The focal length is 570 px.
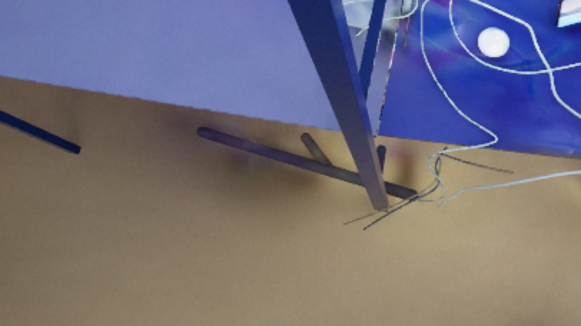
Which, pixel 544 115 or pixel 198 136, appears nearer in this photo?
pixel 544 115

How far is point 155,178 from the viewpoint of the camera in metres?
2.027

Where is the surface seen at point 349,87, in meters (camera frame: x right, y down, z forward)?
(0.078, -0.099, 0.738)

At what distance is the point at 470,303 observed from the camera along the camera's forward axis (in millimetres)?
1723

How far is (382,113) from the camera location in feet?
3.724

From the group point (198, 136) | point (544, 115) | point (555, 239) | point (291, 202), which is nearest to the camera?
point (544, 115)

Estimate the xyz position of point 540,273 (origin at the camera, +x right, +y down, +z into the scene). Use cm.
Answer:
(75.3, 33.4, 170.1)

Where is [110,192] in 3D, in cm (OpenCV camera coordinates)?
(-64.2, 10.4, 204.9)

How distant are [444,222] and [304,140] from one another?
1.733 feet

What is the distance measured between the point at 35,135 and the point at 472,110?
1414 mm

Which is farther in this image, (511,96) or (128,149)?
(128,149)

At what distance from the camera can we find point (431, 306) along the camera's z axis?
5.721 ft

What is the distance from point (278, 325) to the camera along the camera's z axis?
5.989ft

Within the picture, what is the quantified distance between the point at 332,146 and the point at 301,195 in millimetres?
197

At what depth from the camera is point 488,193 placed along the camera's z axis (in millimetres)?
1783

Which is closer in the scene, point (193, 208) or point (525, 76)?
point (525, 76)

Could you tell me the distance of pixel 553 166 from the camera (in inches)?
69.34

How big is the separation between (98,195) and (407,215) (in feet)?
3.586

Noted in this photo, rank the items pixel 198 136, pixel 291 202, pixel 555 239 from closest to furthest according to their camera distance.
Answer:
pixel 555 239 → pixel 291 202 → pixel 198 136

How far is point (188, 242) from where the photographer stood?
194.8cm

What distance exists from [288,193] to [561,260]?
2.866 ft

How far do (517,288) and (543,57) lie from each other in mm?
886

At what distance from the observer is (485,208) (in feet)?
5.824
